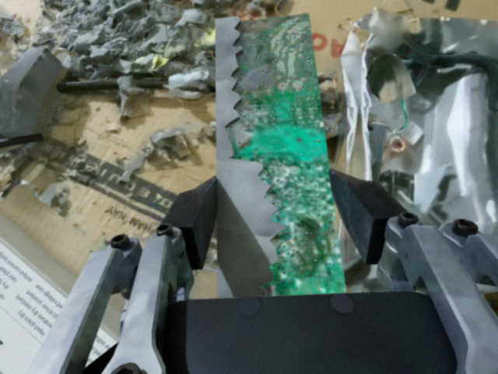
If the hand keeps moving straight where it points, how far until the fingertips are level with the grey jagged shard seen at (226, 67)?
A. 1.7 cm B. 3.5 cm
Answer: B
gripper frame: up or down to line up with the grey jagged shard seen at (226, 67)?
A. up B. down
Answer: A
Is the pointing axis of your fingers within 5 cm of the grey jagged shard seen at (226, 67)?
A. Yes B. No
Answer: B
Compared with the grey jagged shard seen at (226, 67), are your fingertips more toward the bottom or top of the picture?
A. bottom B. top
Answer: A
